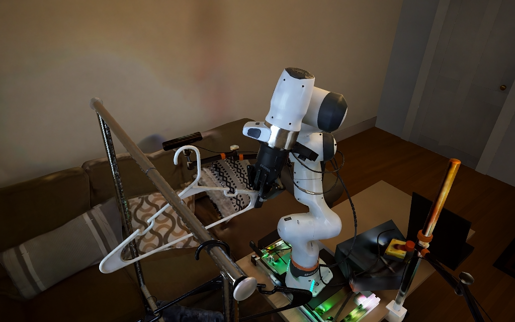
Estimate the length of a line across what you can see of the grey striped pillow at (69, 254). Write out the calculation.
True span ≈ 27.7 cm
Endpoints: (56, 228), (78, 272)
Span in the image = √((78 - 56)² + (272 - 228)²) = 49 px
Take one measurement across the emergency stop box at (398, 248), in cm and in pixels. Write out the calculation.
True span ≈ 10.0 cm
Endpoints: (396, 261), (401, 240)
Span in the image = √((401 - 396)² + (261 - 240)²) = 22 px
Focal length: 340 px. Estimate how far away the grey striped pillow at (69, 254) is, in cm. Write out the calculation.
Depth = focal length × true span / span in the image = 340 × 27.7 / 49 = 192.2 cm
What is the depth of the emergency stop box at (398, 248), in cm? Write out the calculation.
Depth = focal length × true span / span in the image = 340 × 10.0 / 22 = 154.5 cm
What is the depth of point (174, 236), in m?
2.007
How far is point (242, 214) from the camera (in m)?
2.383
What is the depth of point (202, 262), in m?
2.031
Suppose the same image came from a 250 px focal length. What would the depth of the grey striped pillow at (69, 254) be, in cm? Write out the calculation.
Depth = focal length × true span / span in the image = 250 × 27.7 / 49 = 141.3 cm
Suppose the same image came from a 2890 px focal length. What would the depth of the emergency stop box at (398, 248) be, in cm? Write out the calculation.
Depth = focal length × true span / span in the image = 2890 × 10.0 / 22 = 1313.6 cm
